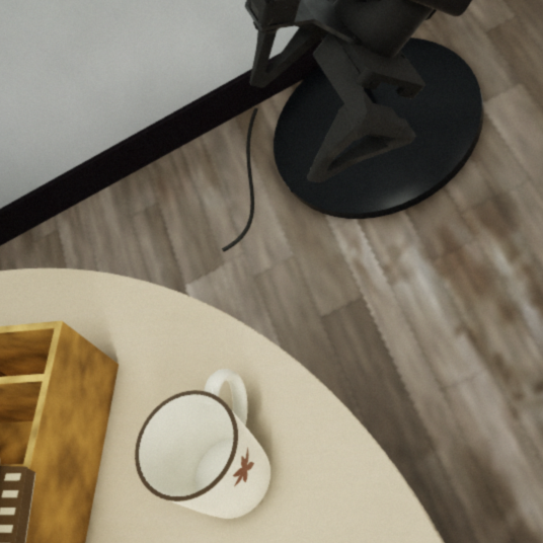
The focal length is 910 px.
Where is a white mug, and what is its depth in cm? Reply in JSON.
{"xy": [194, 437], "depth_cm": 68.2}
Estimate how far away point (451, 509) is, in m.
1.362
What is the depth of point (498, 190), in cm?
159.7
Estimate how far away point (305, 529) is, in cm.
65.0
